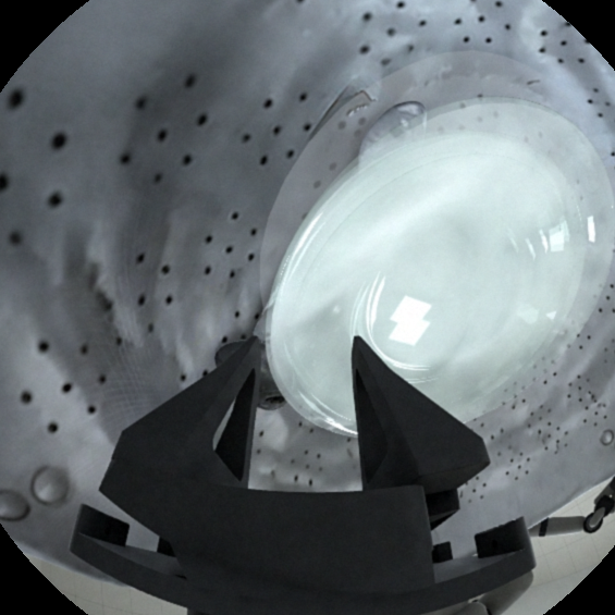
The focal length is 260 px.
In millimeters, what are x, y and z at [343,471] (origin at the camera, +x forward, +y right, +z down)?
(208, 32, 151)

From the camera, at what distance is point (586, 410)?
6.32 inches

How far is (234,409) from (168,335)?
0.04 m

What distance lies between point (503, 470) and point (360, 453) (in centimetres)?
26.1

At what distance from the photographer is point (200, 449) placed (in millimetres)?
56

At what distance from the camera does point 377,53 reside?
66 millimetres

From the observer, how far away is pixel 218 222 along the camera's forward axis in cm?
10.1

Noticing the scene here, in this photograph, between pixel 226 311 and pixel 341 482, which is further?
pixel 341 482

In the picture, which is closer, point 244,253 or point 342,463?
point 244,253

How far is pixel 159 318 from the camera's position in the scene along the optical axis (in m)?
0.10

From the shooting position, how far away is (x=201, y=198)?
8.6 cm

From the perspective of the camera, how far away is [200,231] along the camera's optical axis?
96 mm

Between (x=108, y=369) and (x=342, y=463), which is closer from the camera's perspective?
(x=108, y=369)

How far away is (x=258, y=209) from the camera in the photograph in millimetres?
112

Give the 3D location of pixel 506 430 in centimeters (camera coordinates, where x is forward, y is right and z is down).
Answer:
(22.1, 23.2, 14.4)

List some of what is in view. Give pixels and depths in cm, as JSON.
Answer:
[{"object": "glass plate", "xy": [429, 226], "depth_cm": 10.6}]

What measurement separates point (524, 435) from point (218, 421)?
332 millimetres

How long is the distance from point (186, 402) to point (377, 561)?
0.06 m
